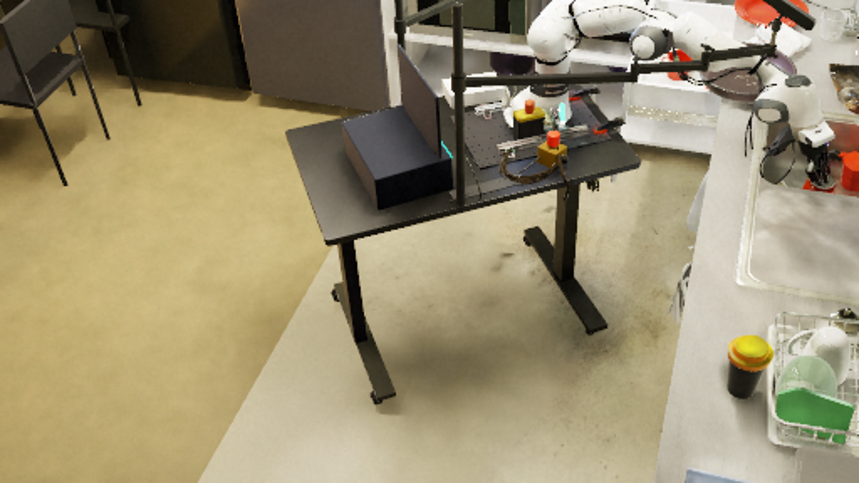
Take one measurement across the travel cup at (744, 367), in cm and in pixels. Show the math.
Actual size: about 8.6 cm
Opposite edges: (728, 367), (767, 367)
Size in pixels = 767 - 728 = 39 px
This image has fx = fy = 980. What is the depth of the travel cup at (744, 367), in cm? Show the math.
Distance from the camera = focal length * actual size / size in pixels = 980 * 8.6 / 39 = 216.1 cm
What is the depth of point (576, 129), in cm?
319.7
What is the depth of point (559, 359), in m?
3.576
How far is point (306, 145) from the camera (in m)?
3.252
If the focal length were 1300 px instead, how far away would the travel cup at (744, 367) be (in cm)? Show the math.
Distance from the camera = focal length * actual size / size in pixels = 1300 * 8.6 / 39 = 286.7 cm
